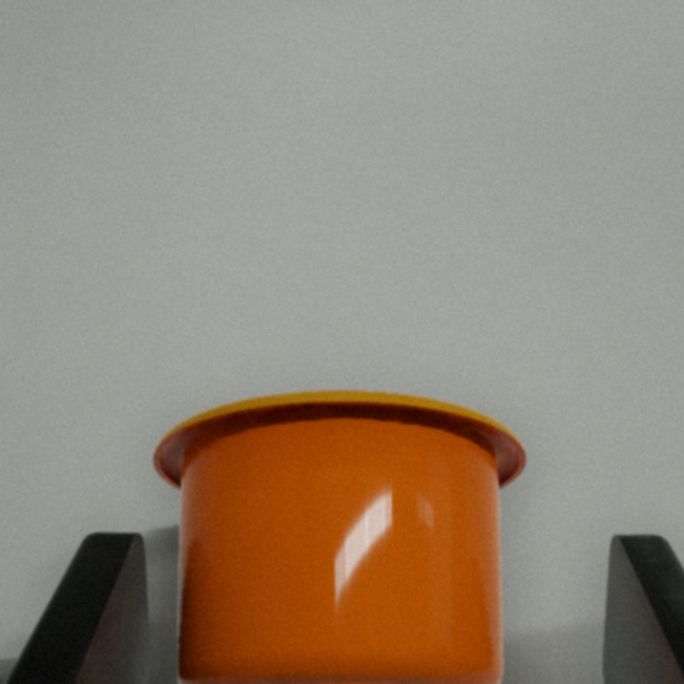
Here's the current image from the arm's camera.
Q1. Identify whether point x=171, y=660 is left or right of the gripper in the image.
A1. Left, that's it.

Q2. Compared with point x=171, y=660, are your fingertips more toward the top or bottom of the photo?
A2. The fingertips are nearer the top of the photo than point x=171, y=660.

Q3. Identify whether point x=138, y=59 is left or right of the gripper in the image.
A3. Left, that's it.

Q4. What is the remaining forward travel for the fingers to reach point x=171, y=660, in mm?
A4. 9 millimeters forward.

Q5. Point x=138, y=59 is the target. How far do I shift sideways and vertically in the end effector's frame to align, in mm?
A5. Move 48 millimeters left and 63 millimeters up.

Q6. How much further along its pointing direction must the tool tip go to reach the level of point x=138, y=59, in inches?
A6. I'd say 4.2 inches.

